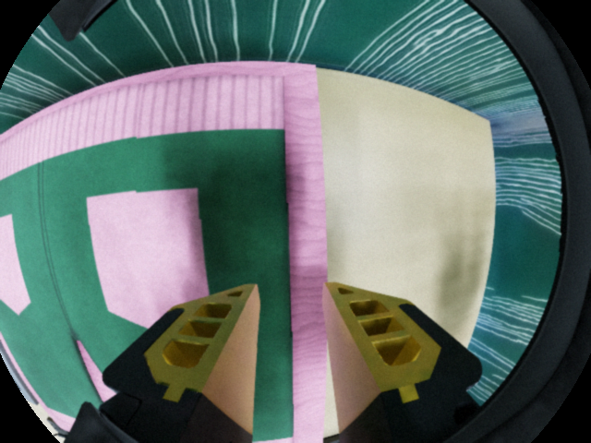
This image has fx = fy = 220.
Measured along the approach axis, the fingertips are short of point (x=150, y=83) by 42 millimeters.
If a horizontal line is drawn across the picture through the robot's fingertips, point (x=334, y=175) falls above it.
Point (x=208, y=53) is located 195 millimeters from the end effector's fingertips.
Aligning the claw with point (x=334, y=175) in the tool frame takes 41 millimeters right and 17 millimeters up.
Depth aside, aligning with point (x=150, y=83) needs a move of 72 millimeters left and 96 millimeters up.
